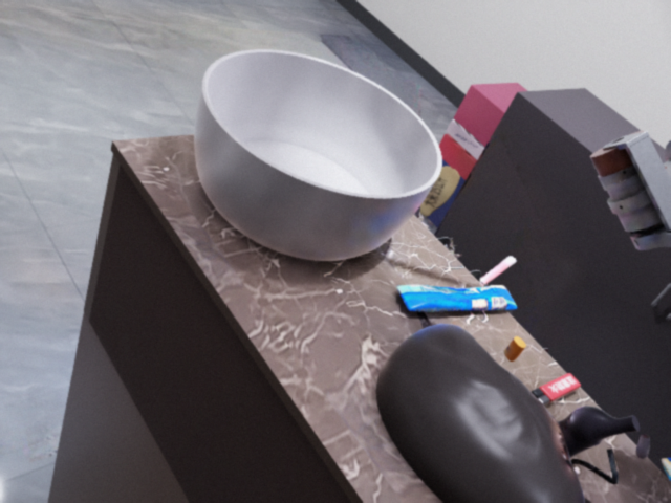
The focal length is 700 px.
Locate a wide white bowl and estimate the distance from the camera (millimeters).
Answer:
[264, 171], 745 millimeters

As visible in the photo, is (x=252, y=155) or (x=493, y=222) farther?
(x=493, y=222)

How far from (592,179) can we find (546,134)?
22.7 cm

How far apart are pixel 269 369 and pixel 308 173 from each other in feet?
1.176

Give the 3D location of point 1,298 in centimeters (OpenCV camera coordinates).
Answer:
(-94.9, 13.3, 198.8)

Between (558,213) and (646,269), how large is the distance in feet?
1.150

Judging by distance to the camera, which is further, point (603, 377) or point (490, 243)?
point (490, 243)

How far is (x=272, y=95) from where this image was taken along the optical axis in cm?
98.5

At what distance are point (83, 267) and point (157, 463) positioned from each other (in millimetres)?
1341

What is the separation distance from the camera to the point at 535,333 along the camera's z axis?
2.585 m

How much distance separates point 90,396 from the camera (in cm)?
113.3

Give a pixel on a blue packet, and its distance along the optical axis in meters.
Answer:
(441, 296), 0.856 meters

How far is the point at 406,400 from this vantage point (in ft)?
2.259

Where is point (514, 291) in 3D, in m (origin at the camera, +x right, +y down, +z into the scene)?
(0.670, 0.151, 2.621)

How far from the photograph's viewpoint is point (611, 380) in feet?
7.819

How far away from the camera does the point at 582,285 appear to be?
2.401 metres

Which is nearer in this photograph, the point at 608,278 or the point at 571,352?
the point at 608,278

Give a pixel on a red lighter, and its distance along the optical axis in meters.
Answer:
(570, 386), 0.831 meters

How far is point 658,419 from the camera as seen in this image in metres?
2.280

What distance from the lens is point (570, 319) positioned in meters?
2.459

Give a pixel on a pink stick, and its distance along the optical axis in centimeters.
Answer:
(506,264), 132.6 centimeters
